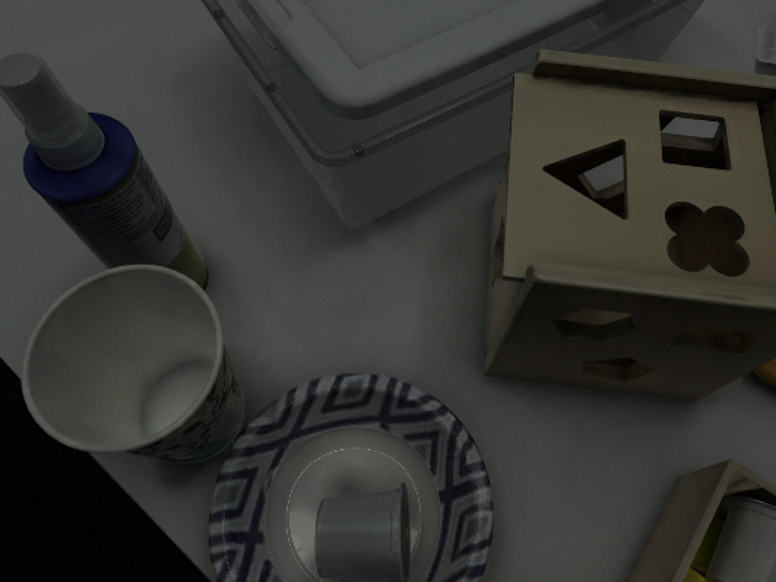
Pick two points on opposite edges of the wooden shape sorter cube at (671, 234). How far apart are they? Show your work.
Physical span: about 19.1 cm
Edge pixels: (653, 396), (692, 65)
Span in the image = sqrt((692 - 653)^2 + (396 - 65)^2) = 333 px
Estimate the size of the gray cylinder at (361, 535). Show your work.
Physical span: about 5.1 cm
Edge pixels: (316, 535), (410, 535)
Span in the image = 410 - 316 = 94 px
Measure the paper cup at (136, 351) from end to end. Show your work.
Physical span: about 8.9 cm
Edge pixels: (125, 453), (146, 264)
Span in the image = sqrt((146 - 125)^2 + (453 - 264)^2) = 190 px
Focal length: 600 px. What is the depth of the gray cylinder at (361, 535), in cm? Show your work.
Depth = focal length * physical span / span in the image = 600 * 5.1 / 94 = 32.6 cm
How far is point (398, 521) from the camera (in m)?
0.303
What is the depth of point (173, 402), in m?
0.369
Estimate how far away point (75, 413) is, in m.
0.292
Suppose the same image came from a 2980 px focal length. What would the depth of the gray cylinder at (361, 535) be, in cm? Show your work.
Depth = focal length * physical span / span in the image = 2980 * 5.1 / 94 = 161.7 cm
